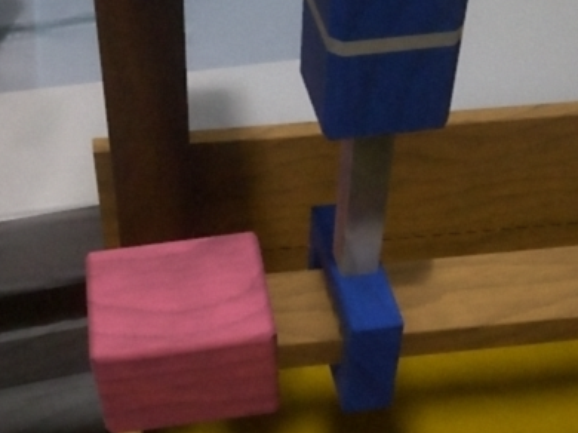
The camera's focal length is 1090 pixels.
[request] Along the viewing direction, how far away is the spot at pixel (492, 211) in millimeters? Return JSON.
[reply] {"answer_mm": 266}
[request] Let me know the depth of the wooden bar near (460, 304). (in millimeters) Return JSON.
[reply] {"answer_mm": 175}
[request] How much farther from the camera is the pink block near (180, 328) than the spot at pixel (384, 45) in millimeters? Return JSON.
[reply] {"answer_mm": 27}
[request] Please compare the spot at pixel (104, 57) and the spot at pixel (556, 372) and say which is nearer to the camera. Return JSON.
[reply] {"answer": "spot at pixel (104, 57)"}
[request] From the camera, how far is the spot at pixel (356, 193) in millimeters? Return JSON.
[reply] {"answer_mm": 157}
